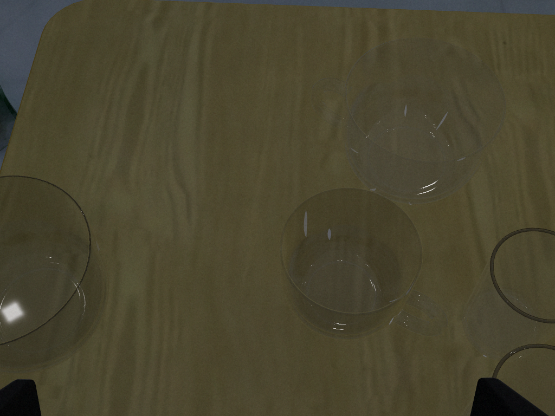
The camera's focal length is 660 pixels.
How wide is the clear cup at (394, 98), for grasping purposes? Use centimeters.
About 10.9cm.
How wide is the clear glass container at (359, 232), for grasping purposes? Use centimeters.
About 7.8cm.
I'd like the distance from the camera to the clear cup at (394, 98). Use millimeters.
About 477mm.
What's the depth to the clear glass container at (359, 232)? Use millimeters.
About 419mm.
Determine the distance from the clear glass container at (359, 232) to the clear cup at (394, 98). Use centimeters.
About 11.6cm.
